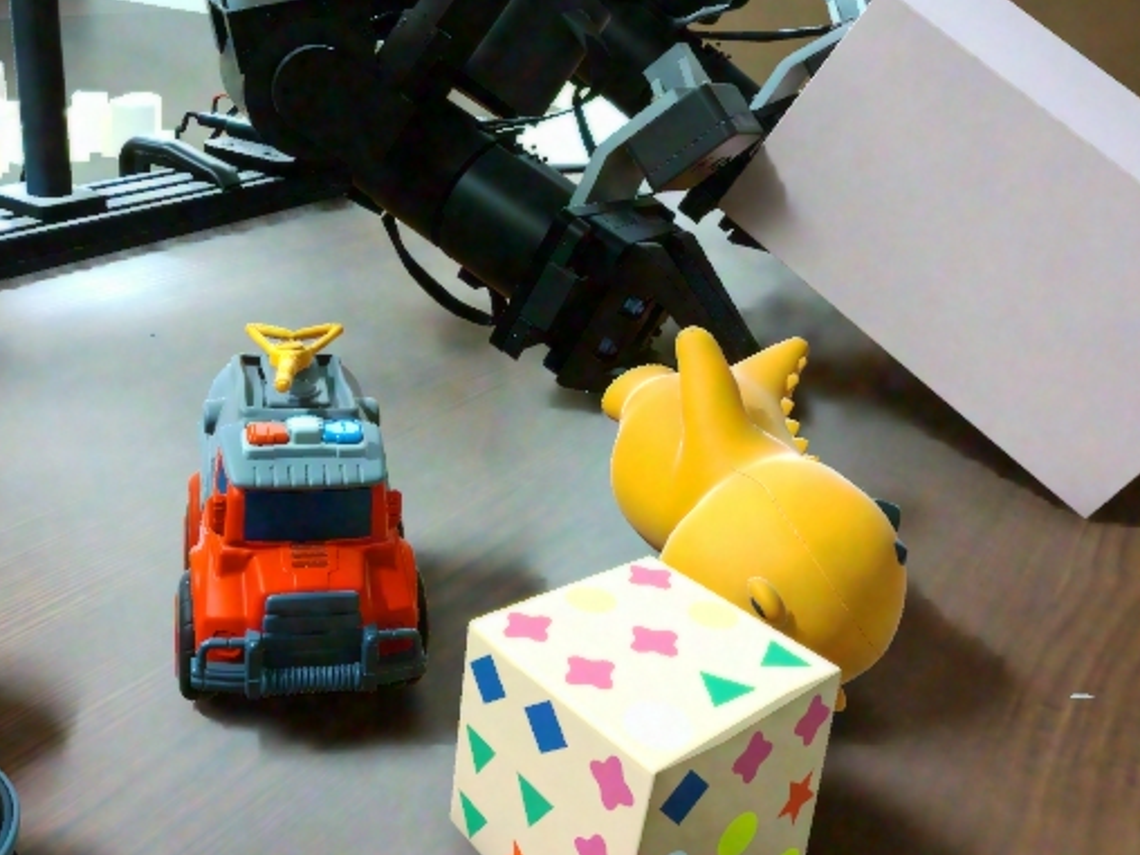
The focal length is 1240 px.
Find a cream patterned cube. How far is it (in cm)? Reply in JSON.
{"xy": [674, 750], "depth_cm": 22.8}
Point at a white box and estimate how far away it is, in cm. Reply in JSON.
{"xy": [986, 171], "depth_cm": 44.6}
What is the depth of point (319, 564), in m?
0.300
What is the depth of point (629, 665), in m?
0.250
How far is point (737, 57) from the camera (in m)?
1.256
